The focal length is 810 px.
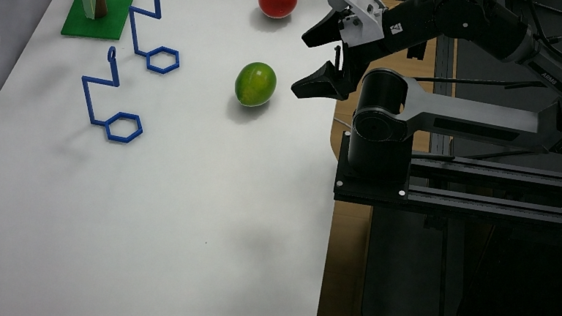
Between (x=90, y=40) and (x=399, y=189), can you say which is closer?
(x=399, y=189)

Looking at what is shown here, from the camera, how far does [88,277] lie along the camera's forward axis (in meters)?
1.163

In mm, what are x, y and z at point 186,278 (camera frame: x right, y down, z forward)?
(-135, 173, 1168)

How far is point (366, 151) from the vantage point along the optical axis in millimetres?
1183

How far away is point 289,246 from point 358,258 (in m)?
0.918

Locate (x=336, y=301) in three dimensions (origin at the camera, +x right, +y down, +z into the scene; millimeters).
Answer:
(137, 355, 2015)

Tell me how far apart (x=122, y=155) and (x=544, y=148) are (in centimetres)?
65.1

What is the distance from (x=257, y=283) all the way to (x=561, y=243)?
0.649 metres

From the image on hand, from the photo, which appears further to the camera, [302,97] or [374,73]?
[374,73]

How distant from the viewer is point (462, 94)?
1410 millimetres

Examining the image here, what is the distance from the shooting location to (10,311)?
3.683 ft

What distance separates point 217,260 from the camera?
119.0 centimetres

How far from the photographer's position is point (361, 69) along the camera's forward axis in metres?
1.063

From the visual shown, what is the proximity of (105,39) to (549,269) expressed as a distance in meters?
0.945

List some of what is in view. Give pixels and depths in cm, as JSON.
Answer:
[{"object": "green lime", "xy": [252, 92], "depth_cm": 135.3}, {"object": "blue hanging holder", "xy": [171, 68], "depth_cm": 144.4}]

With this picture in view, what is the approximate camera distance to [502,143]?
1131 millimetres

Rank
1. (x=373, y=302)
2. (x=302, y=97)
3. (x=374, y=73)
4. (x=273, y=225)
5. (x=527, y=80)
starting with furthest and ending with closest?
(x=373, y=302)
(x=527, y=80)
(x=273, y=225)
(x=374, y=73)
(x=302, y=97)

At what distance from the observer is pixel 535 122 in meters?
1.113
